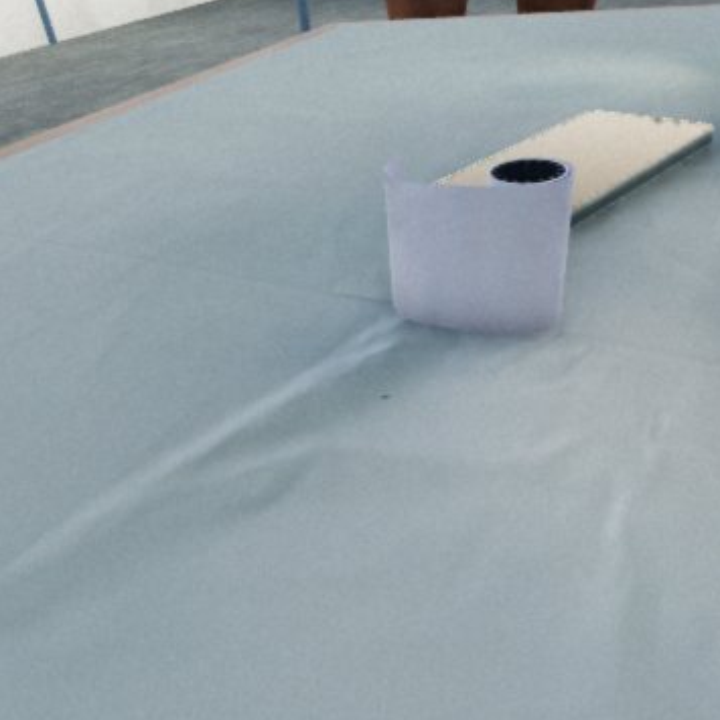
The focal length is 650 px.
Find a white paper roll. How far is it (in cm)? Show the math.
Location: (504, 234)
Endpoints: (389, 241), (567, 246)
Apparent size = √((567 - 389)² + (246 - 241)²) = 178 px
Real size ≈ 6.3 cm
Depth = focal length × real size / apparent size = 650 × 6.3 / 178 = 23.0 cm
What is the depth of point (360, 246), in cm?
31.8
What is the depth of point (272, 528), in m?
0.178
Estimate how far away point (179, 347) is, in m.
0.262
